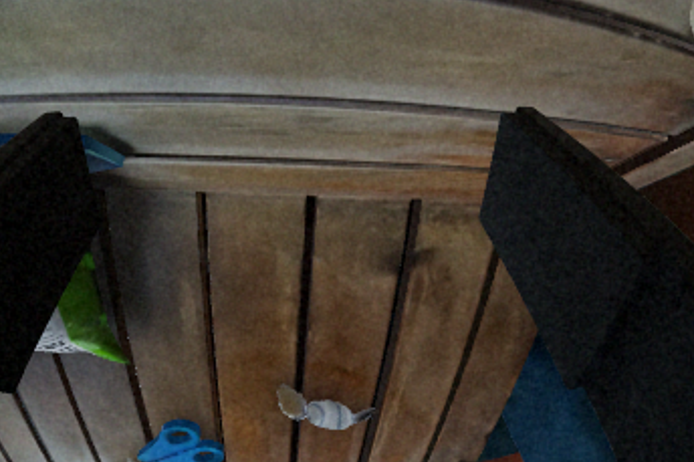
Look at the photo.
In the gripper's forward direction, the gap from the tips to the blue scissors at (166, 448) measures 10.0 centimetres.
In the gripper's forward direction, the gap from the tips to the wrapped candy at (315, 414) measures 10.4 centimetres.
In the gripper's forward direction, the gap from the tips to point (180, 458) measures 9.8 centimetres.
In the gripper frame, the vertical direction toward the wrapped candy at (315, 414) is down.
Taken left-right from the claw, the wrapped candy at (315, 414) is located 1.7 centimetres right.
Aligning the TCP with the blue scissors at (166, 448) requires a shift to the left.
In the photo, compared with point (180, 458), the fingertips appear higher.
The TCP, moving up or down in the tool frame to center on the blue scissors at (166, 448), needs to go 31.5 centimetres down.
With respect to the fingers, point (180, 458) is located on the left.
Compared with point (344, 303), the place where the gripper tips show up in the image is higher.
